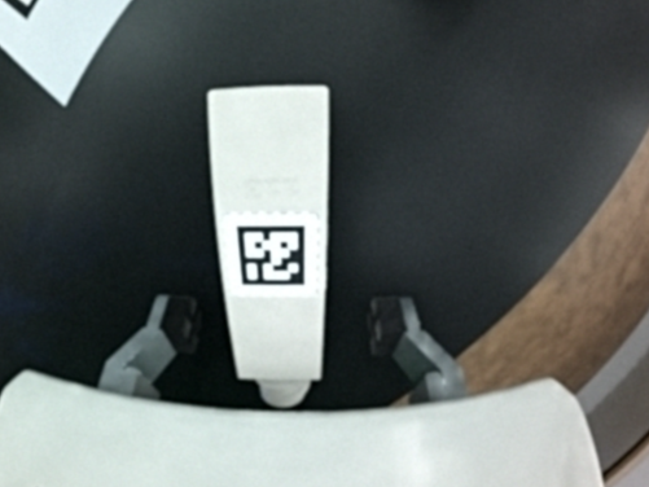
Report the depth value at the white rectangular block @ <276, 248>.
9.0 centimetres.
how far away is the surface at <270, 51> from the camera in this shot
9.5 centimetres.
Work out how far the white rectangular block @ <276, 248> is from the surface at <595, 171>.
16.6 centimetres.
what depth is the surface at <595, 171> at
12.2 centimetres.
